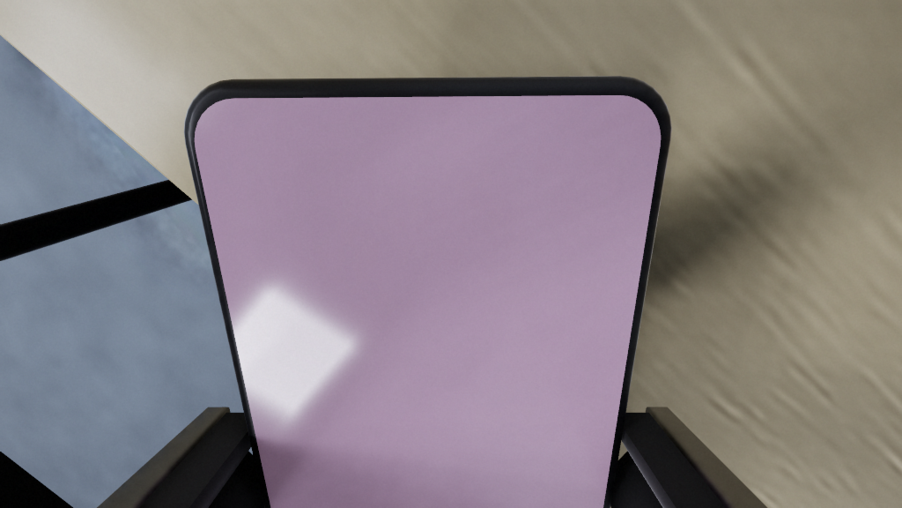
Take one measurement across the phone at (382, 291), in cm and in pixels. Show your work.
Actual size ≈ 7.2 cm
Endpoints: (217, 291), (645, 291)
Apparent size = 645 - 217 = 428 px
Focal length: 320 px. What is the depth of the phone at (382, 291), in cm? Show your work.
Depth = focal length × actual size / apparent size = 320 × 7.2 / 428 = 5.4 cm
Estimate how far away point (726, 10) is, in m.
0.085
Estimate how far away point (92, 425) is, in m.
1.249
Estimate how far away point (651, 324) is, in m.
0.111
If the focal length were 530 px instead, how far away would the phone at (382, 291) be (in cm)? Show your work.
Depth = focal length × actual size / apparent size = 530 × 7.2 / 428 = 8.9 cm
